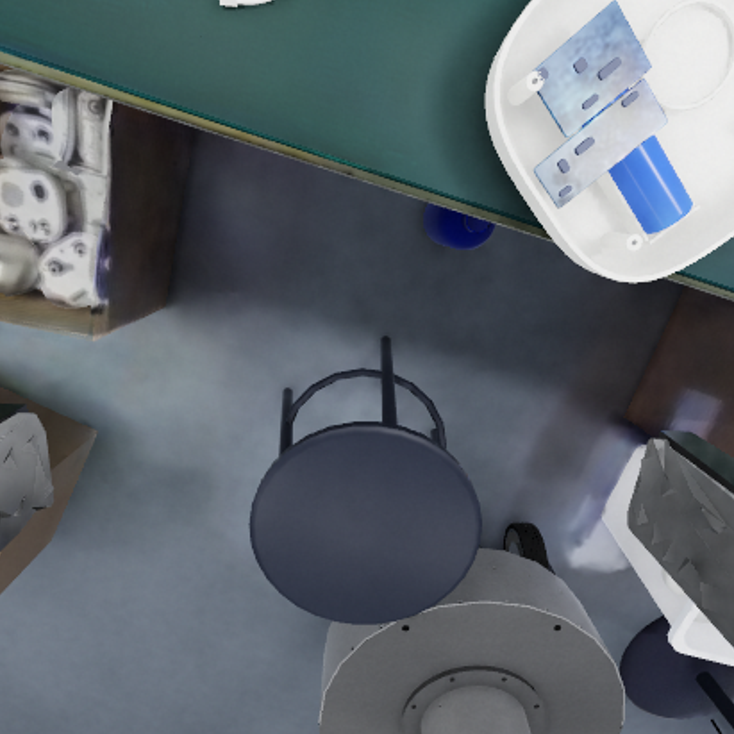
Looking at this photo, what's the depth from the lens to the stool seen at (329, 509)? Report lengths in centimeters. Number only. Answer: 63.2
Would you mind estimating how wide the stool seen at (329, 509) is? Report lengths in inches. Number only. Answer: 11.1
